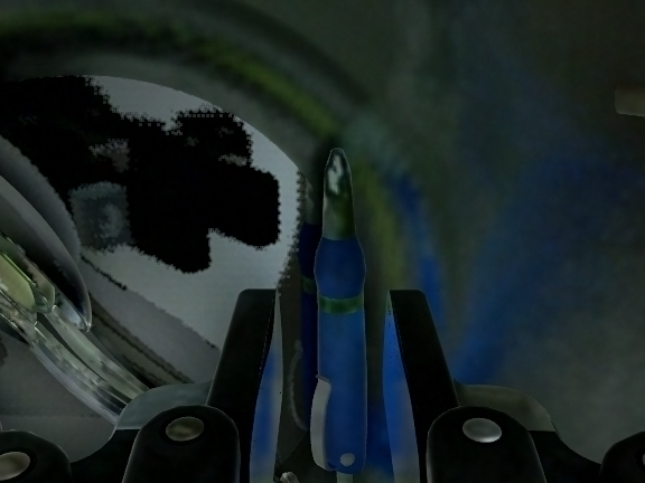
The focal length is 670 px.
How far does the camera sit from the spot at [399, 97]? 12.0cm.
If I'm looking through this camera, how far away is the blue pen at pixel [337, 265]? 14.6cm.
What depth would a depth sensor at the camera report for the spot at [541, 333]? 12.7cm.
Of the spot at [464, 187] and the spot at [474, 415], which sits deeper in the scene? The spot at [464, 187].
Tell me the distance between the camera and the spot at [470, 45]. 7.8cm.
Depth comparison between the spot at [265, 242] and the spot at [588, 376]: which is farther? The spot at [265, 242].
